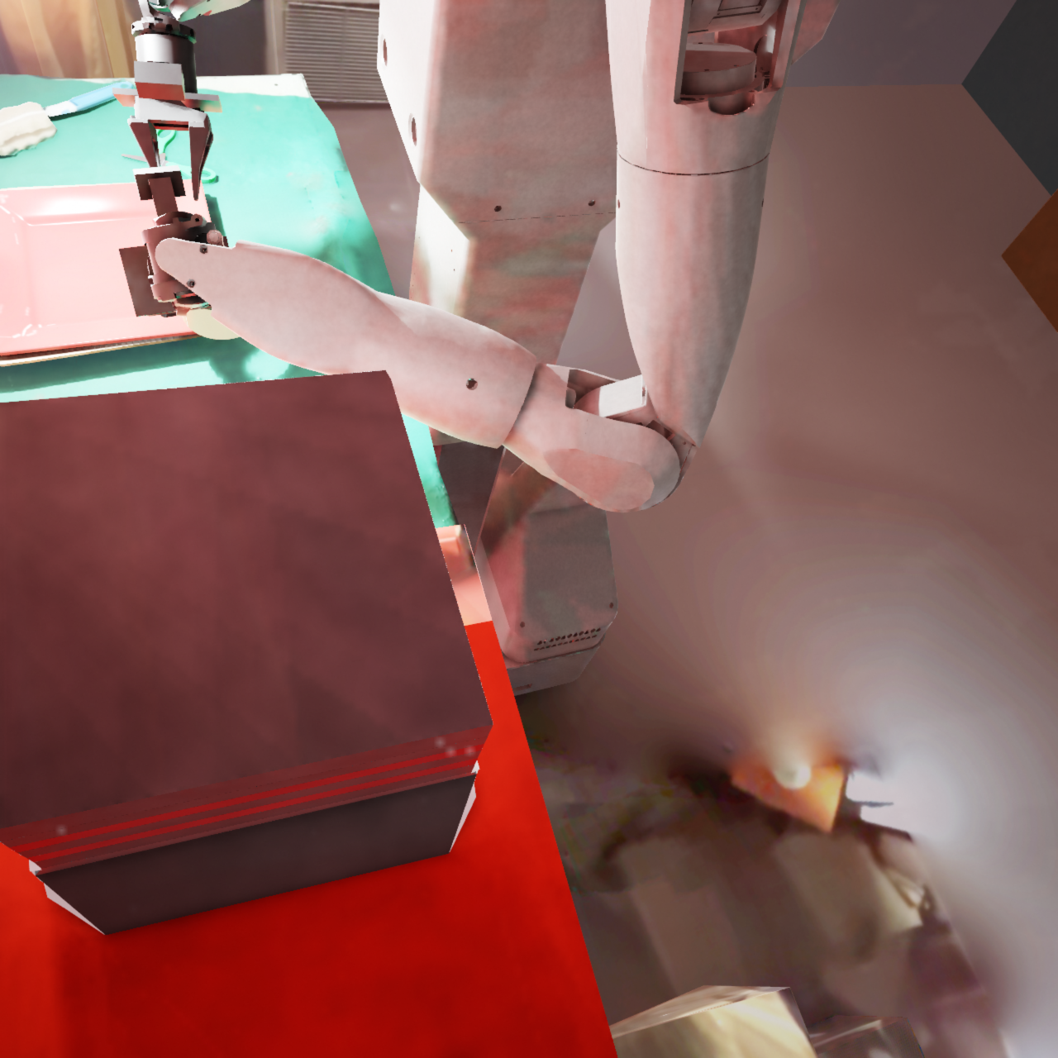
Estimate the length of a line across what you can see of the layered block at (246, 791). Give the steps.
Physical size ~ 23.9 cm
Endpoints: (4, 844), (485, 740)
Size in pixels = sqrt((485 - 4)**2 + (844 - 740)**2) = 492 px
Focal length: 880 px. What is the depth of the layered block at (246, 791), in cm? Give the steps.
Depth = focal length * physical size / size in pixels = 880 * 23.9 / 492 = 42.7 cm
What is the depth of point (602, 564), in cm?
166.8
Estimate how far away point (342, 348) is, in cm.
76.3
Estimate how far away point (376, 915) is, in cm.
56.2
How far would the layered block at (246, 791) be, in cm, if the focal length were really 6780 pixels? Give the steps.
Depth = focal length * physical size / size in pixels = 6780 * 23.9 / 492 = 329.4 cm
